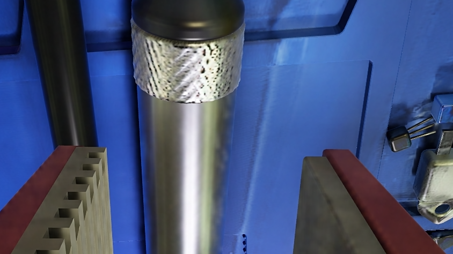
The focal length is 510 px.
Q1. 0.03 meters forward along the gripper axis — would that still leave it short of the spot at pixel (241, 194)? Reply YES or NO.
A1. YES

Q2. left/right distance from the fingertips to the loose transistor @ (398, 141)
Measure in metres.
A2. 0.044 meters to the right

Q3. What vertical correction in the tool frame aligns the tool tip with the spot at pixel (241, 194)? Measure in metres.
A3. 0.021 meters down

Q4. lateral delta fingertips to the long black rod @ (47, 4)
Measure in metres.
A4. 0.025 meters to the left

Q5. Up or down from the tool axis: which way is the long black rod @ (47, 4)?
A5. up

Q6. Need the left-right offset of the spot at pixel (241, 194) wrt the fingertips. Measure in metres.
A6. 0.010 meters to the right

